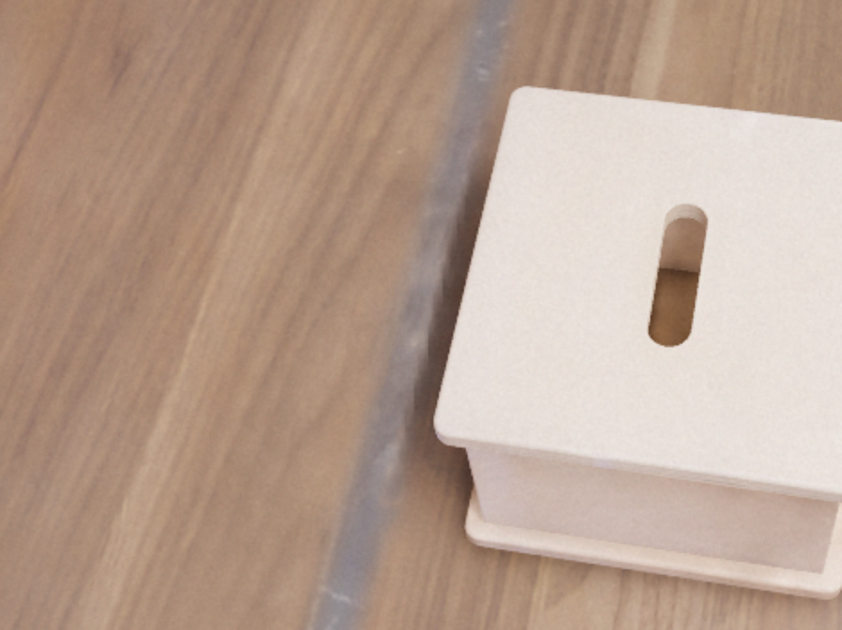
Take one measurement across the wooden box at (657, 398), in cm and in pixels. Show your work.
Real size ≈ 18.2 cm
Opposite edges: (638, 570), (690, 103)
Size in the image = √((690 − 638)² + (570 − 103)²) = 470 px
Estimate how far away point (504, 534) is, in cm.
64.9
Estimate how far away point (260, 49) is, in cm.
80.1
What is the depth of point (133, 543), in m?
0.668
